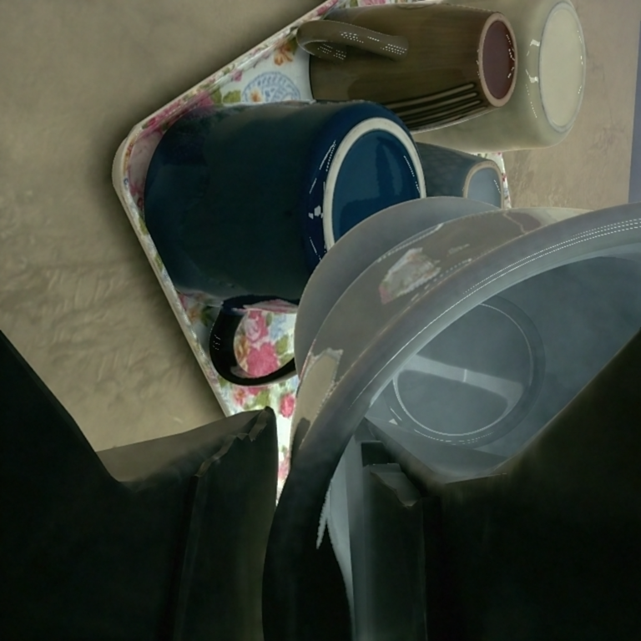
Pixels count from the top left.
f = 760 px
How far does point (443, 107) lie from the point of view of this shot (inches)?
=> Roughly 13.9 inches from the viewpoint.
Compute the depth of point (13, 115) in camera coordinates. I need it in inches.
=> Around 10.4 inches.
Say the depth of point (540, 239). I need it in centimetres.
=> Somewhere near 7.3 centimetres.
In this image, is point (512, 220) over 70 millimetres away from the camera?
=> Yes
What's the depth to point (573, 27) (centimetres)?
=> Point (573, 27) sits about 41.8 centimetres away.
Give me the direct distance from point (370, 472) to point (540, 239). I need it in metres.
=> It comes to 0.028 metres.
